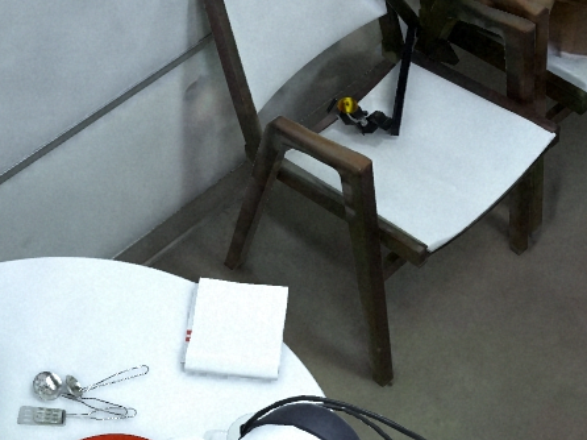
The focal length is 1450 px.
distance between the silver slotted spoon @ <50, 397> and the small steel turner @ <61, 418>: 0.04 m
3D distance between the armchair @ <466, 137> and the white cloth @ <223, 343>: 0.95 m
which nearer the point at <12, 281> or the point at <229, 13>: the point at <12, 281>
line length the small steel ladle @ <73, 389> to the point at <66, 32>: 0.70 m
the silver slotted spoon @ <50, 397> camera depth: 2.17 m
